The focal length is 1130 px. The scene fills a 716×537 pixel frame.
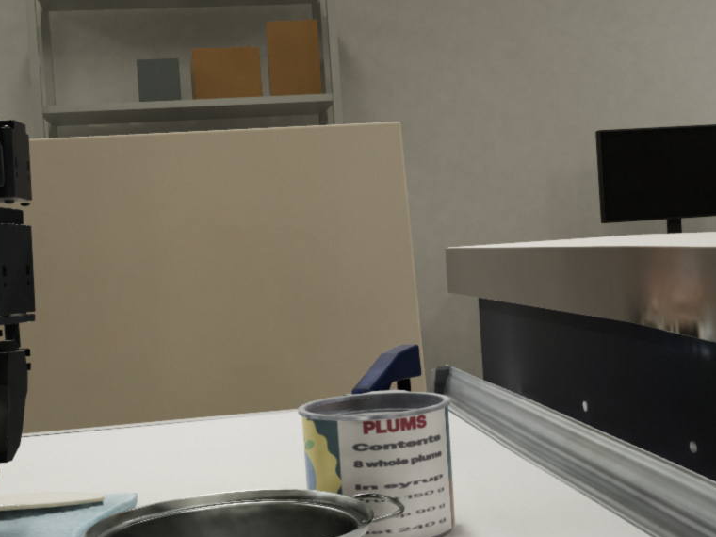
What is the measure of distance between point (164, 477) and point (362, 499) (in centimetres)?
21.2

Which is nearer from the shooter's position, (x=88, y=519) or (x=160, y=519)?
(x=160, y=519)

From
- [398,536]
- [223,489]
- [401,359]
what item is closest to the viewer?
[398,536]

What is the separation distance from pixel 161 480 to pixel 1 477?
110 millimetres

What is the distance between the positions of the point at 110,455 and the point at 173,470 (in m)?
0.081

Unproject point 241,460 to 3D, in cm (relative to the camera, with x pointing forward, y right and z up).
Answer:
(67.0, -6.9, -11.4)

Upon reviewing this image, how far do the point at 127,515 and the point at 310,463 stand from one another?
85 mm

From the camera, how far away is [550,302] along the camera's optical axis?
62.7cm

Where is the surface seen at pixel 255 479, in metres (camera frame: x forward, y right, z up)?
(0.613, -0.055, -0.114)

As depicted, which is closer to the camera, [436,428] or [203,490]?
[436,428]

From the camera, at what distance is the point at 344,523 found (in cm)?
41.7

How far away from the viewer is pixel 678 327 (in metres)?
0.447

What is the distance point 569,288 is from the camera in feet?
1.947

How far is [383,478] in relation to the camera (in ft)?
1.495

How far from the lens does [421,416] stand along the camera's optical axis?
0.461m

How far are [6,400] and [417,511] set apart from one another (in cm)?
18.1

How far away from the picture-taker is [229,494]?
443 mm

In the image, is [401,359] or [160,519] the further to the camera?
[401,359]

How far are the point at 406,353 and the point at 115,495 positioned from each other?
1.179 feet

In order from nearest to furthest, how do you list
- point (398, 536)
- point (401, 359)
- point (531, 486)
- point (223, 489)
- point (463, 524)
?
point (398, 536), point (463, 524), point (531, 486), point (223, 489), point (401, 359)

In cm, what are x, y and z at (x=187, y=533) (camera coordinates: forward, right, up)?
(43.4, -6.5, -10.2)

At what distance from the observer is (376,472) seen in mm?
456

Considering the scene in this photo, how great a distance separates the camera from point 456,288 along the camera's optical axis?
0.848 metres
